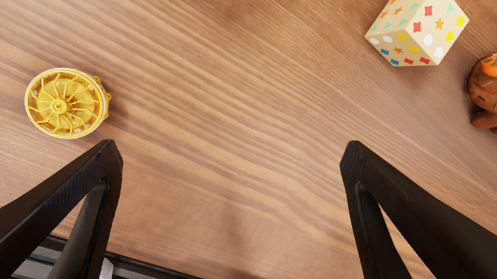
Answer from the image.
depth of the point at 331,204	29 cm
the small yellow round toy at 46,101 left or right of hand	left
the patterned cube at 426,33 left-right relation to gripper	right
sideways alignment to the point at 331,204	10 cm to the right
fingertip advance needed to reach the point at 365,119	14 cm
the point at 365,119 horizontal side vs hand	right
fingers to the patterned cube at 426,33 forward along the gripper's axis	14 cm
